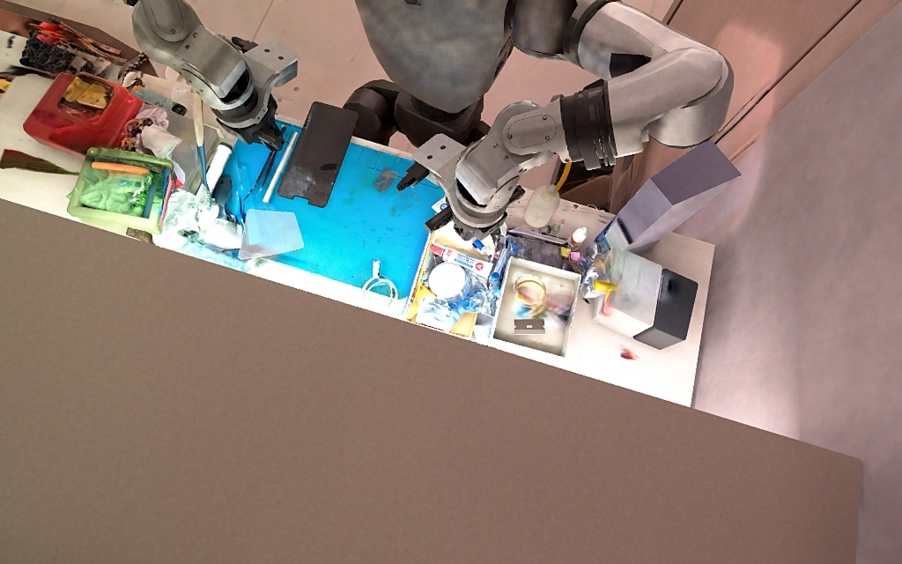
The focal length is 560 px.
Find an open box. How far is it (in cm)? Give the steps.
Pixel: (560, 305)
Edge pixels: (525, 355), (547, 265)
Size in pixels = sqrt((547 - 525)^2 + (355 - 265)^2) = 93 px
Real size: about 11.8 cm
Depth = focal length * real size / size in pixels = 560 * 11.8 / 93 = 71.1 cm
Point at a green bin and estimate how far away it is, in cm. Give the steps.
Pixel: (112, 176)
Edge pixels: (78, 177), (163, 202)
Size in pixels = sqrt((163 - 78)^2 + (202 - 177)^2) = 89 px
Real size: about 10.8 cm
Depth = focal length * real size / size in pixels = 560 * 10.8 / 89 = 68.0 cm
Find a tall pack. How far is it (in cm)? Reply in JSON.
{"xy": [703, 163], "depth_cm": 58.4}
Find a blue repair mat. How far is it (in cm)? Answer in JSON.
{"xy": [379, 230], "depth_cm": 75.9}
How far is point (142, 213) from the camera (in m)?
0.694
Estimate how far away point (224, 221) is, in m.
0.734
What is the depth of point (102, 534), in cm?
37.4
